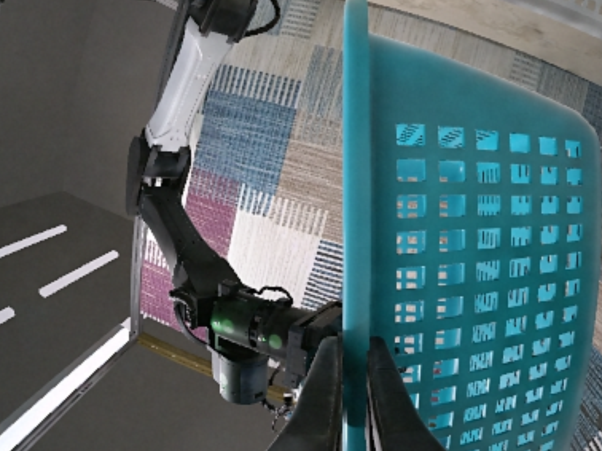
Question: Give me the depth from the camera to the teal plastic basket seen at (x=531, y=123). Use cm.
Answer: 10.7 centimeters.

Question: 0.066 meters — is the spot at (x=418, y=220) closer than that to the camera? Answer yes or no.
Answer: No.

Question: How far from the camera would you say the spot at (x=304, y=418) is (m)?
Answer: 0.067 meters.

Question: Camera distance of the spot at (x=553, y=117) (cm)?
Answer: 10.9 centimeters.

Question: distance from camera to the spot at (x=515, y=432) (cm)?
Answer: 11.3 centimeters.

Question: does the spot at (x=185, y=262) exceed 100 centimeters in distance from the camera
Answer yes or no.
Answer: No.

